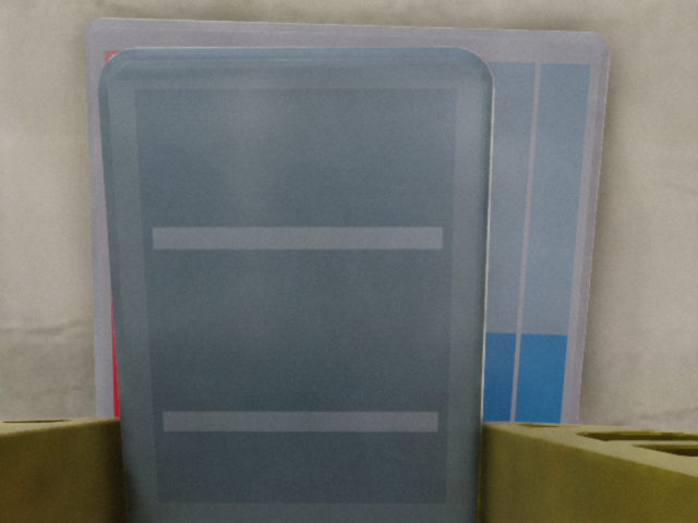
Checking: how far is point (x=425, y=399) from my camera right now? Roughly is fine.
approx. 7 cm

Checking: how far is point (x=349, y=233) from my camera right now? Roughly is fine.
approx. 6 cm

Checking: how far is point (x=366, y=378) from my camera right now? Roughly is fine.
approx. 7 cm

